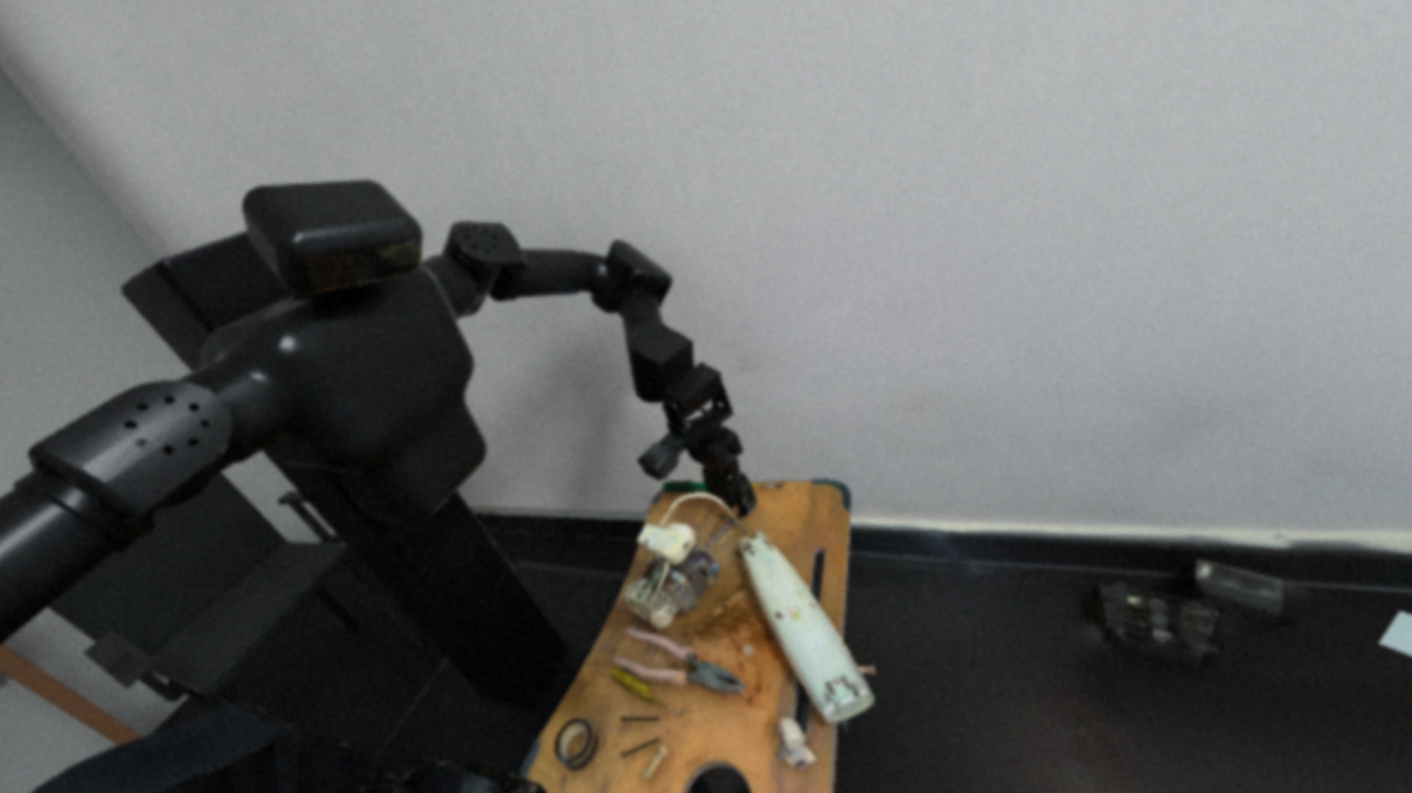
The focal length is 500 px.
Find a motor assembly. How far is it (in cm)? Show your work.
Location: (685, 564)
Edge pixels: (660, 628), (686, 526)
Size in pixels = sqrt((686 - 660)^2 + (628 - 526)^2) = 105 px
Actual size ≈ 15.3 cm
Distance = focal length * actual size / size in pixels = 500 * 15.3 / 105 = 72.9 cm
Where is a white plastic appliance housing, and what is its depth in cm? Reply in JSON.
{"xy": [844, 700], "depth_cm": 55.3}
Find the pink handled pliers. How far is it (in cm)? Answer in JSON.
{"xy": [718, 680], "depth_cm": 65.3}
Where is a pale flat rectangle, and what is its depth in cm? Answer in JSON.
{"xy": [1406, 630], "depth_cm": 83.7}
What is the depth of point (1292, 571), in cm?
93.6
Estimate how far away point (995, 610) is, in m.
1.101
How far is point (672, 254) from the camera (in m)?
1.100
